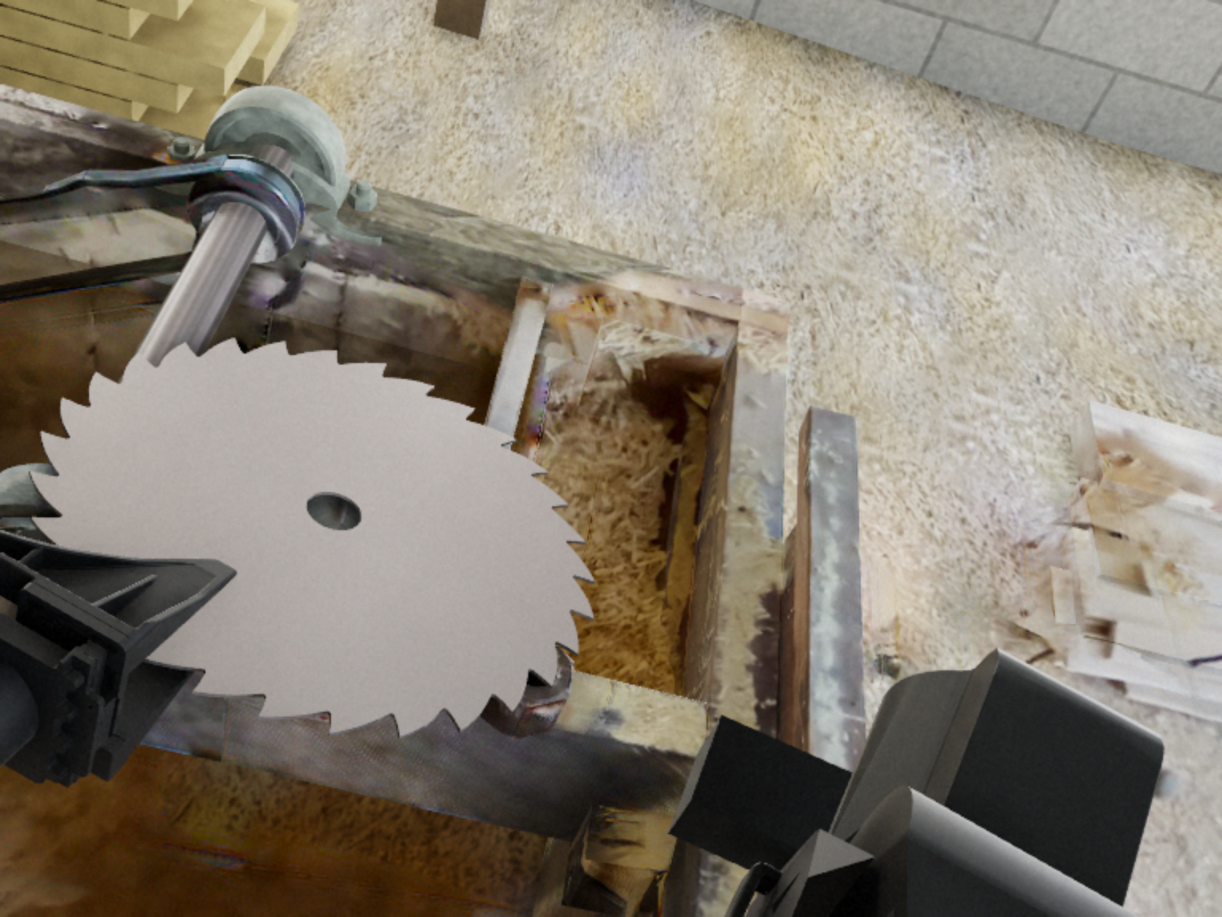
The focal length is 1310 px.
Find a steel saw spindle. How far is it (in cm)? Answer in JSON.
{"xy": [258, 225], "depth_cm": 88.0}
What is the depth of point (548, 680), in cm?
67.6
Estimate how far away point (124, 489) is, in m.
0.662
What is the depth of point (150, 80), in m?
1.950
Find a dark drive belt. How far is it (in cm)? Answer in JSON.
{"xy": [97, 179], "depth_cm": 89.6}
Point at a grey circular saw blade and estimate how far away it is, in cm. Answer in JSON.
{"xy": [494, 572], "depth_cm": 72.4}
